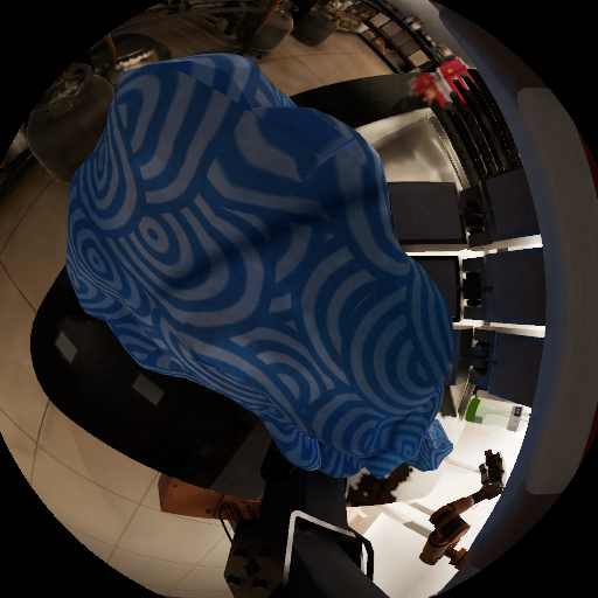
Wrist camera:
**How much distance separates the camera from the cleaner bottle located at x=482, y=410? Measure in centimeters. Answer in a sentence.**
The camera depth at the cleaner bottle located at x=482, y=410 is 46.7 cm.

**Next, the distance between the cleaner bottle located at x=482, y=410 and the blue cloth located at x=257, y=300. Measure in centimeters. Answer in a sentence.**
distance from the cleaner bottle located at x=482, y=410 to the blue cloth located at x=257, y=300 is roughly 79.2 cm

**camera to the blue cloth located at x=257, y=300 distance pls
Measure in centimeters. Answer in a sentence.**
The blue cloth located at x=257, y=300 lies at roughly 3.5 cm from the camera.

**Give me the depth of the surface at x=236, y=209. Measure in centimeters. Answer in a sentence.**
Seen from the camera, the surface at x=236, y=209 lies at a depth of 2.7 cm.

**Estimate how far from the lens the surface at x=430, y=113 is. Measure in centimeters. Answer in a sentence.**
Measured from the camera, the surface at x=430, y=113 is 40.3 cm away.

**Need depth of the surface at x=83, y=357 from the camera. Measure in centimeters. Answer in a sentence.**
From where the picture was taken, the surface at x=83, y=357 is about 9.5 cm away.

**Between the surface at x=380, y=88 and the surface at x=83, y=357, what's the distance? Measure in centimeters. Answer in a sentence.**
The estimated distance from the surface at x=83, y=357 to the surface at x=380, y=88 is 59.3 cm.

